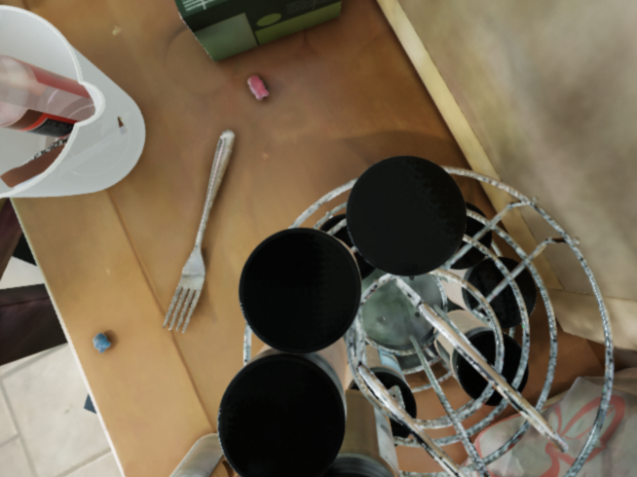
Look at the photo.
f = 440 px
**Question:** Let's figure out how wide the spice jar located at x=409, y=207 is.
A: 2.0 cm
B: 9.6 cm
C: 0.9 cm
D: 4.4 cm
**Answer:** D

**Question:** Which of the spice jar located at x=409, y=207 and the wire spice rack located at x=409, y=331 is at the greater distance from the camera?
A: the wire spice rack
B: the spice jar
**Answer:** A

